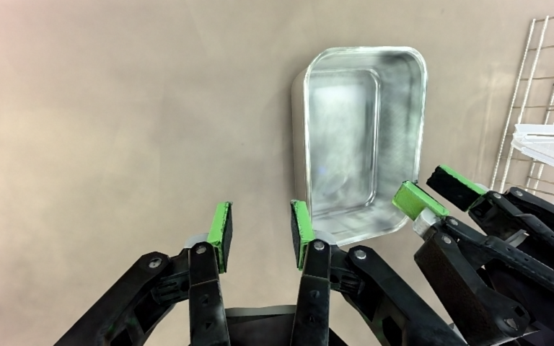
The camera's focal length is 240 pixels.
Centering the tool tip on the wire lid rack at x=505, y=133 calls for a sideways translation of thirty-six centimetres to the right.
Pointing the fingers straight at the spot at x=29, y=153 calls for a shift of nineteen centimetres to the left and two centimetres up.
The side offset from the fingertips to the spot at x=148, y=90 works out to ten centimetres to the left.
For a straight-on approach to the spot at x=317, y=116, shift the end effector six centimetres to the right and three centimetres up.
In the gripper's frame, the spot at x=148, y=90 sits relative to its pointing line, up or down, at six centimetres up.
The approach depth from the fingertips to the wire lid rack is about nineteen centimetres.
Along the camera's viewing axis, the spot at x=29, y=153 is twenty centimetres out.
